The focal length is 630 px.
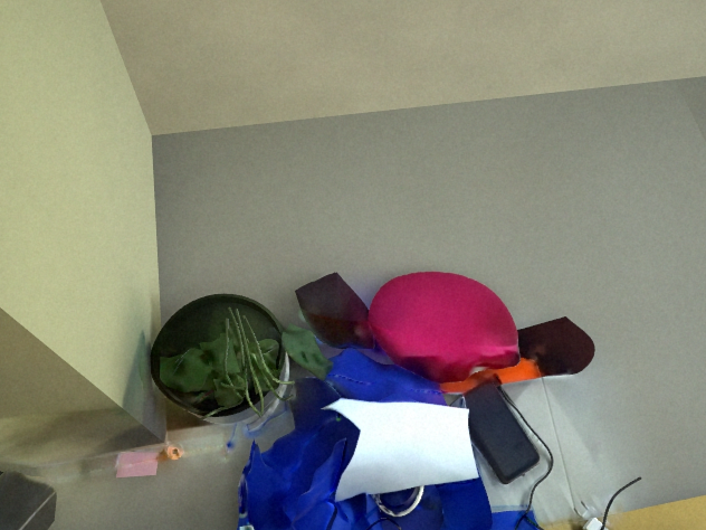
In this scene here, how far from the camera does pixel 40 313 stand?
0.581 meters

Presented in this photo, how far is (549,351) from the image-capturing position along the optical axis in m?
1.150

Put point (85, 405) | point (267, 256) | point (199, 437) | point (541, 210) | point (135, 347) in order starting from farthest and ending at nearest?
point (541, 210), point (267, 256), point (199, 437), point (135, 347), point (85, 405)

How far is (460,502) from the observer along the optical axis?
100.9 centimetres

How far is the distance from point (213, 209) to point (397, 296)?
412mm

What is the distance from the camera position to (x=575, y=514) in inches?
41.20

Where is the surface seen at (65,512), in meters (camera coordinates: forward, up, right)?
(1.007, -0.395, -0.459)

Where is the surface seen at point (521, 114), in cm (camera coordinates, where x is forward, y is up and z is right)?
(140.6, 33.6, 37.6)

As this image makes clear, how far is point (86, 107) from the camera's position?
2.754 ft

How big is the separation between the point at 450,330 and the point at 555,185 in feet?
1.444

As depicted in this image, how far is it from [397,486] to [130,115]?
788 millimetres

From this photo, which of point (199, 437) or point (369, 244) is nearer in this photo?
point (199, 437)

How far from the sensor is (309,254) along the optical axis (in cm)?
122.8

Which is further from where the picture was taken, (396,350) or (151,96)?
(151,96)

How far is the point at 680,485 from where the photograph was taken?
107.6 cm

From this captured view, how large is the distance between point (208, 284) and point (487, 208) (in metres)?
0.581

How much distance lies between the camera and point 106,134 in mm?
932

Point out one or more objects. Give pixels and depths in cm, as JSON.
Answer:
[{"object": "potted plant", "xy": [230, 378], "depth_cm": 98.4}, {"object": "magenta bag", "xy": [452, 340], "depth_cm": 110.3}, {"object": "crumpled blue sheet", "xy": [315, 520], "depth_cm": 98.1}, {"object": "white sheet", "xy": [402, 455], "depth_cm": 101.6}, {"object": "black phone", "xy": [513, 461], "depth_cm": 106.6}]
